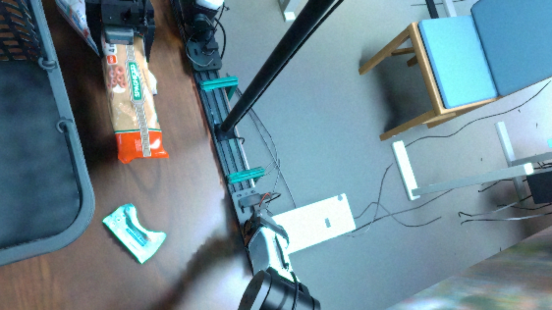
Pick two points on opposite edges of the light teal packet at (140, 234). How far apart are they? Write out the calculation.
Real size: about 12.0 cm
Opposite edges: (116, 209), (155, 251)
Apparent size = sqrt((155 - 116)^2 + (251 - 209)^2) = 57 px
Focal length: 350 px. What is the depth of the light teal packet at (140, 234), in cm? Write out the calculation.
Distance = focal length * real size / apparent size = 350 * 12.0 / 57 = 73.7 cm
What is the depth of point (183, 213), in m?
0.81
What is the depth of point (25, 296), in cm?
68.1
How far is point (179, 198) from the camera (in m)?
0.81
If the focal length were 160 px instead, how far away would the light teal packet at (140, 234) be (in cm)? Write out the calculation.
Distance = focal length * real size / apparent size = 160 * 12.0 / 57 = 33.7 cm
